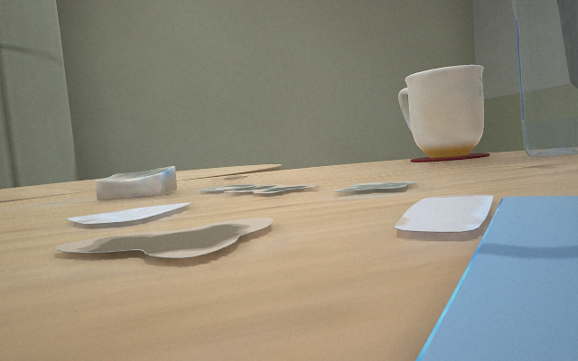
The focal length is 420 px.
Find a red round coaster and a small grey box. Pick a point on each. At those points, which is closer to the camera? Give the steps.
Red round coaster: at (458, 157), depth ~ 48.4 cm
Small grey box: at (128, 186), depth ~ 37.2 cm
Compare the depths: 37.2 < 48.4
Closer to the camera: small grey box
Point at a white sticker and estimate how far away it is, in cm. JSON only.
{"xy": [467, 213], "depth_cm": 13.5}
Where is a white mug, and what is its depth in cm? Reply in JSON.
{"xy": [458, 128], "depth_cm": 48.6}
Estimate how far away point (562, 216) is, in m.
0.105
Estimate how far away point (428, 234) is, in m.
0.122
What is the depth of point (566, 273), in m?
0.063
